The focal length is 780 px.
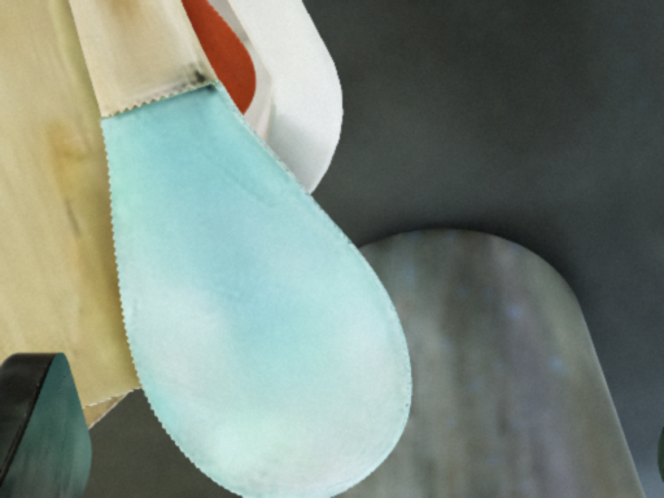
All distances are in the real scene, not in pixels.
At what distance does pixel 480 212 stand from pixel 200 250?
17.5 centimetres

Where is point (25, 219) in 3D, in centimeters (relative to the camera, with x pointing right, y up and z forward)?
(-6.7, 0.6, 17.0)

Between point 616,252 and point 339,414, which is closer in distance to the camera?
point 339,414

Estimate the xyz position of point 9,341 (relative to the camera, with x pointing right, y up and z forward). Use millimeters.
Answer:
(-71, -20, 171)

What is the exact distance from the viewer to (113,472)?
41.0 centimetres

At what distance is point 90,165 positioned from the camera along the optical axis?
0.560ft

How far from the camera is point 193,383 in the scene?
0.17m

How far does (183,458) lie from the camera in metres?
0.40

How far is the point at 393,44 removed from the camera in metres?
0.27

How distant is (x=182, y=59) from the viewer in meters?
0.15

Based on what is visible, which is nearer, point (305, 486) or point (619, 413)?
point (305, 486)

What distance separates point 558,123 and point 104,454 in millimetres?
276

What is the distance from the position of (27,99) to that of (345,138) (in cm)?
14.4

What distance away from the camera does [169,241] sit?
15.5 cm

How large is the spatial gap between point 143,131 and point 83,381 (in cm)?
5.9

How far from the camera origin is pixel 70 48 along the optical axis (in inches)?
6.62

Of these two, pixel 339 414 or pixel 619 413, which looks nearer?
pixel 339 414

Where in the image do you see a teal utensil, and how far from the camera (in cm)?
(275,402), 16.6 cm
